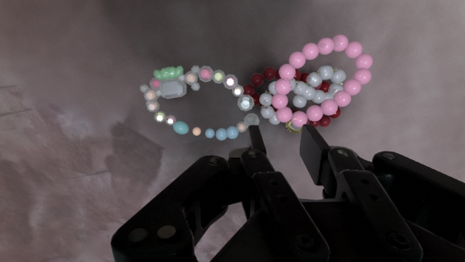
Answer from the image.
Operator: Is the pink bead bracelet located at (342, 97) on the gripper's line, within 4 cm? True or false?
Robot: False.
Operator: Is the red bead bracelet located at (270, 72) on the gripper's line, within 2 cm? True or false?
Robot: False.
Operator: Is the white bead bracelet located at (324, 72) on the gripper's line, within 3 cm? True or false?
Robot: False.
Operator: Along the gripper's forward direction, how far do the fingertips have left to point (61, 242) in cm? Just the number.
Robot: 6.4
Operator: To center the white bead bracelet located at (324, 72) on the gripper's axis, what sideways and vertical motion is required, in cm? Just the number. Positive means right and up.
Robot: [3.7, 3.4]
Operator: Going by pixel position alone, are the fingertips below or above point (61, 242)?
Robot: Above.
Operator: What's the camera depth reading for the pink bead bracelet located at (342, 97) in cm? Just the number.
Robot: 19.1
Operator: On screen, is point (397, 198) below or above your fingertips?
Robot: Below.
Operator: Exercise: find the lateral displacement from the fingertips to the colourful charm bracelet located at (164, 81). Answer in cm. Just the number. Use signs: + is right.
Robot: -8.1
